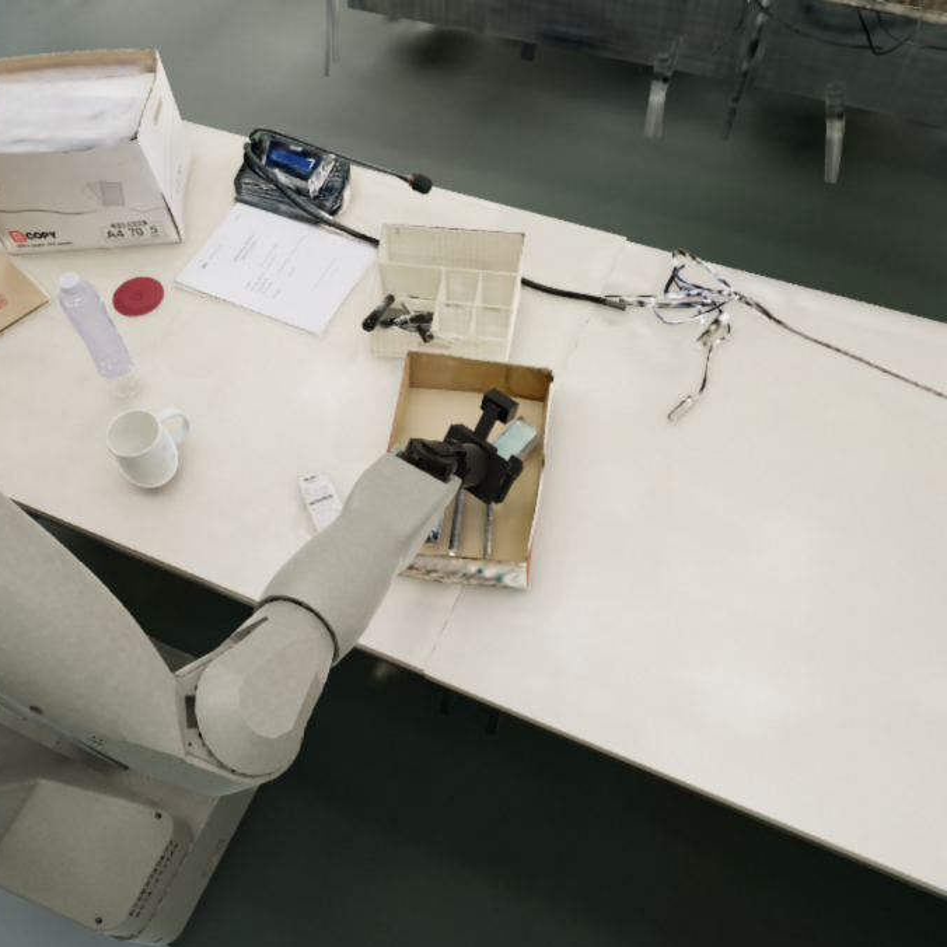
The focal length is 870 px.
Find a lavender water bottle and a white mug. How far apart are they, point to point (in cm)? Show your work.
Lavender water bottle: pixel (102, 339), depth ~ 127.9 cm
White mug: pixel (139, 437), depth ~ 131.9 cm
Difference across the image ~ 14.6 cm
Depth difference = 131.9 - 127.9 = 4.0 cm
Straight-line distance = sqrt(difference across the image**2 + depth difference**2) = sqrt(14.6**2 + 4.0**2) = 15.1 cm
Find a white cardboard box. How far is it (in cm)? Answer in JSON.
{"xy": [123, 177], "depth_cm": 141.9}
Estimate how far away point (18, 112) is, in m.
1.45
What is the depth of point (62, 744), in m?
1.68
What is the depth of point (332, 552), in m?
0.85
